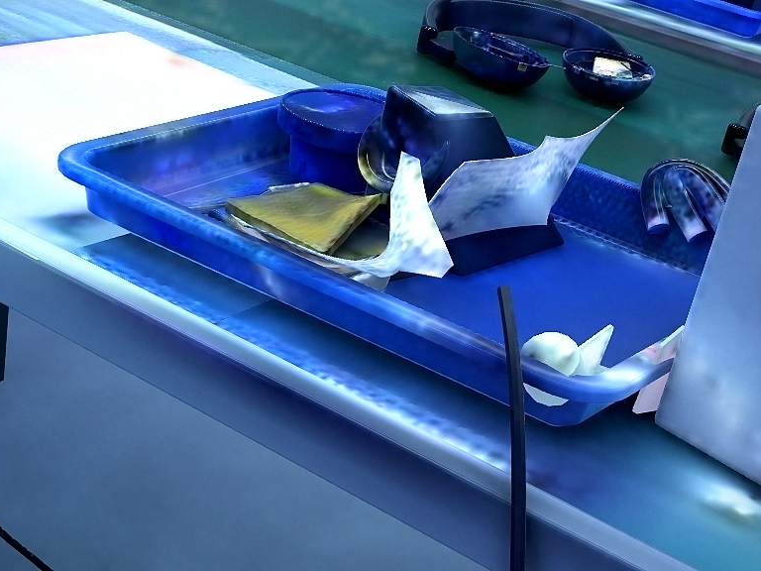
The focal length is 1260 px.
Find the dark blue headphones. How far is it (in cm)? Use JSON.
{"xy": [608, 75], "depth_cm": 88.2}
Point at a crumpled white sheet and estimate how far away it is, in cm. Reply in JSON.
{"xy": [414, 244], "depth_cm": 47.3}
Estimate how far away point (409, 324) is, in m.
0.46
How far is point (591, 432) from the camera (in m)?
0.46
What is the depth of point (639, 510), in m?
0.42
